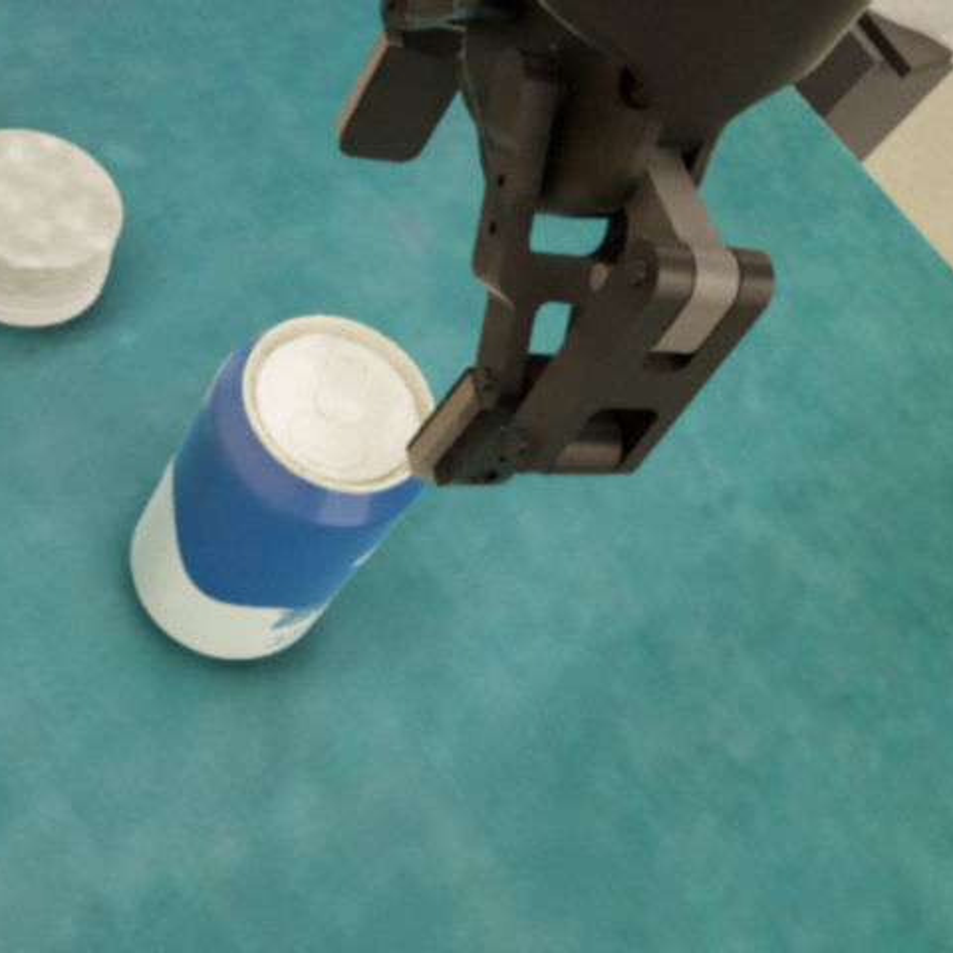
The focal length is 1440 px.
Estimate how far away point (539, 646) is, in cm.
51.7
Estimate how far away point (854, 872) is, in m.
0.53
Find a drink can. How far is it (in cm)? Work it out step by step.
Position in the image: (294, 479)
Edges: (183, 436), (381, 541)
Apparent size = sqrt((381 - 183)^2 + (541 - 436)^2) = 224 px
Real size ≈ 6.2 cm
Depth = focal length * real size / apparent size = 1440 * 6.2 / 224 = 39.9 cm
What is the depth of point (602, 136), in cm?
25.1
